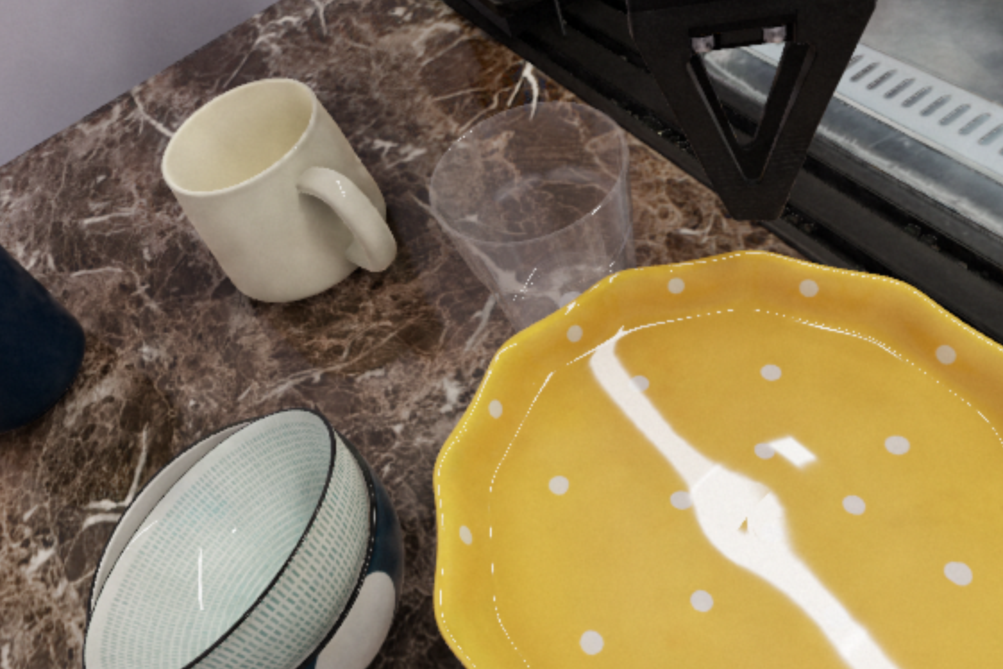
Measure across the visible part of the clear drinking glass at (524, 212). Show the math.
Actual span ~ 7.7 cm
Edges: (458, 250), (629, 155)
Span in the image = sqrt((629 - 458)**2 + (250 - 155)**2) = 196 px
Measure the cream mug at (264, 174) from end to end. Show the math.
Actual span ~ 12.6 cm
Edges: (214, 98), (337, 284)
Span in the image = sqrt((337 - 214)**2 + (284 - 98)**2) = 223 px
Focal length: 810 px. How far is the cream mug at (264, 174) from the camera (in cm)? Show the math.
Depth = focal length * actual span / span in the image = 810 * 12.6 / 223 = 45.8 cm
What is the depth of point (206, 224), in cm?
41.7
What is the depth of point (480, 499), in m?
0.271
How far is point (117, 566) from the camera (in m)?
0.308
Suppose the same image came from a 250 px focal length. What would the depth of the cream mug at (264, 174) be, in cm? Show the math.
Depth = focal length * actual span / span in the image = 250 * 12.6 / 223 = 14.1 cm
